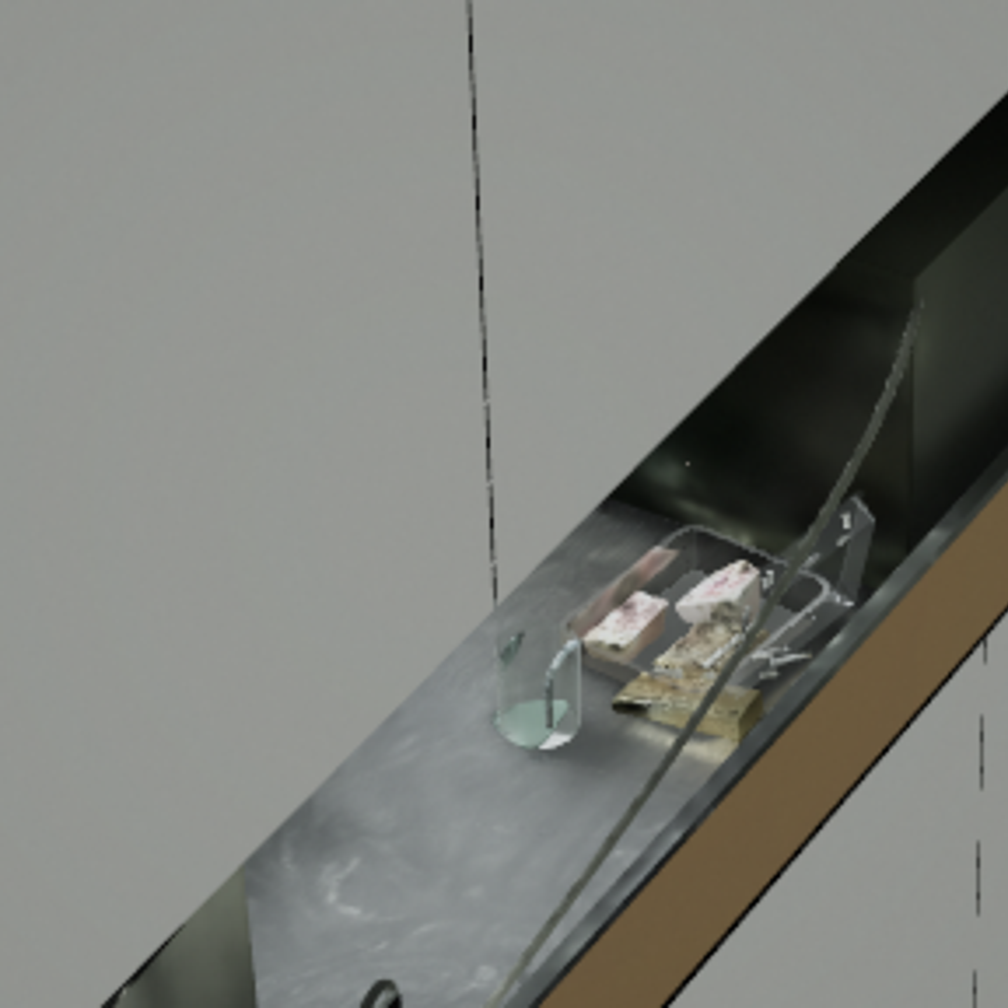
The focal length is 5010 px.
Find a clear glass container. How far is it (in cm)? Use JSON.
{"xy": [540, 691], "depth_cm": 413.4}
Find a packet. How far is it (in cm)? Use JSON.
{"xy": [645, 610], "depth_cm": 427.8}
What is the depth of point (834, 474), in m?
4.260
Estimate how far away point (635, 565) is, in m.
4.311
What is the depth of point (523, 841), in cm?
407.7
